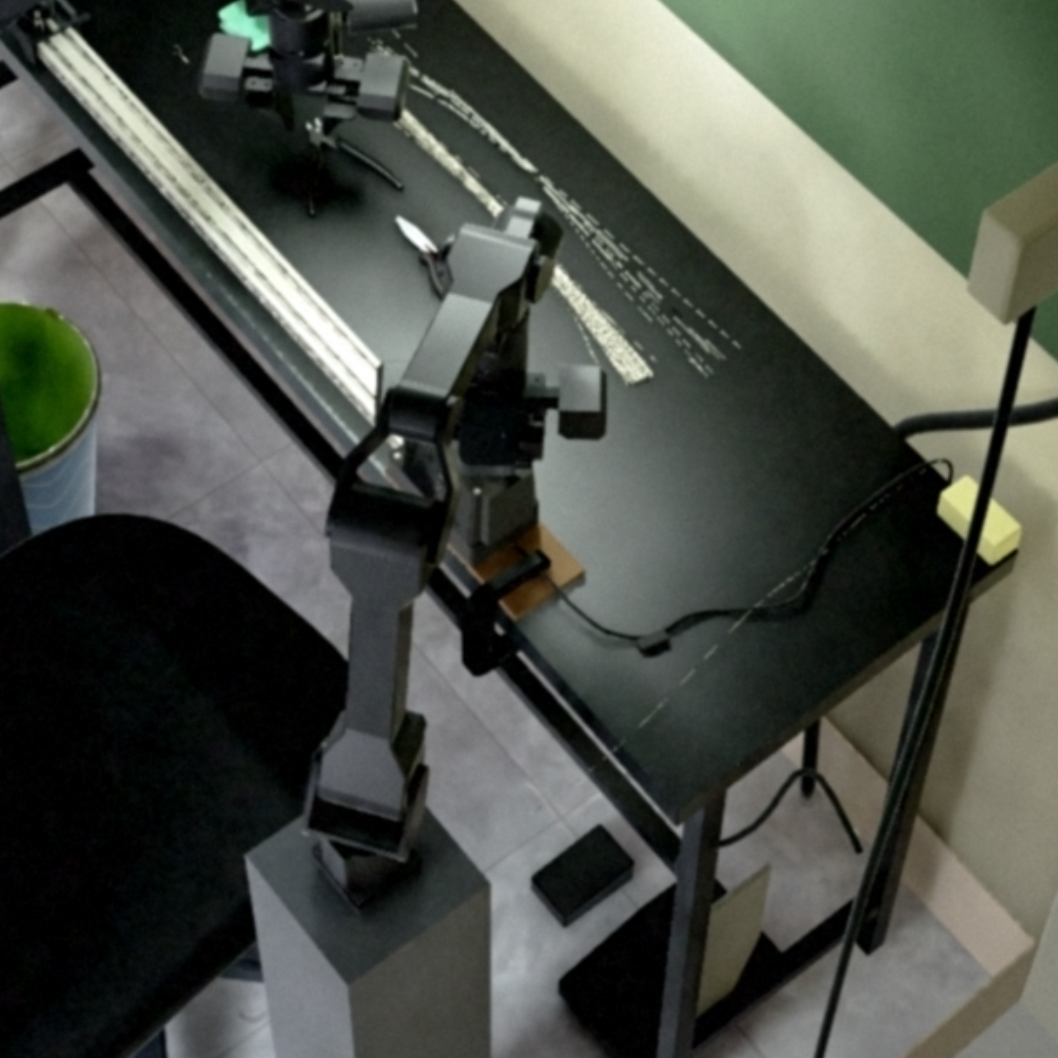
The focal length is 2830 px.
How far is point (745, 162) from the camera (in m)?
2.60
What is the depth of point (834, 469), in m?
2.49
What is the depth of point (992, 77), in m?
2.20
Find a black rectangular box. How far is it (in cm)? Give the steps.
Location: (607, 870)
Edges: (544, 906), (620, 847)
Size in the image = √((620 - 544)² + (906 - 847)²) = 96 px
Real size ≈ 10.4 cm
Depth = focal length × real size / size in the image = 2830 × 10.4 / 96 = 306.6 cm
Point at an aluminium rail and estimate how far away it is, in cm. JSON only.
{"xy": [204, 204], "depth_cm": 262.8}
